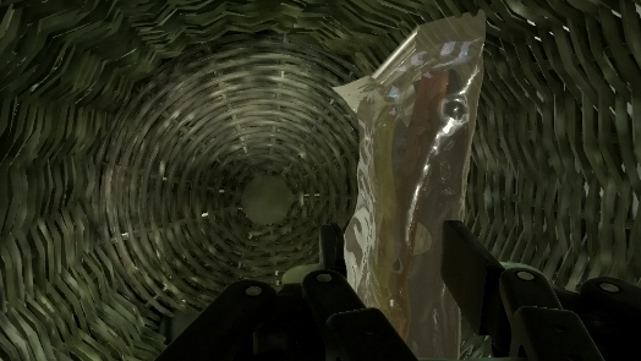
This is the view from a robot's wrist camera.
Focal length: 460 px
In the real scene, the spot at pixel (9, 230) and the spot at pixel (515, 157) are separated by 20 cm, point to point.
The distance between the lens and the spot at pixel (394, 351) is 8 cm.
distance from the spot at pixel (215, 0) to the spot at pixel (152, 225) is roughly 12 cm
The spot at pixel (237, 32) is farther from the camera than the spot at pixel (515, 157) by 4 cm.
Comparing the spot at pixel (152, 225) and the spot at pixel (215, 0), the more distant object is the spot at pixel (152, 225).
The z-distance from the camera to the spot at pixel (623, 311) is 11 cm.
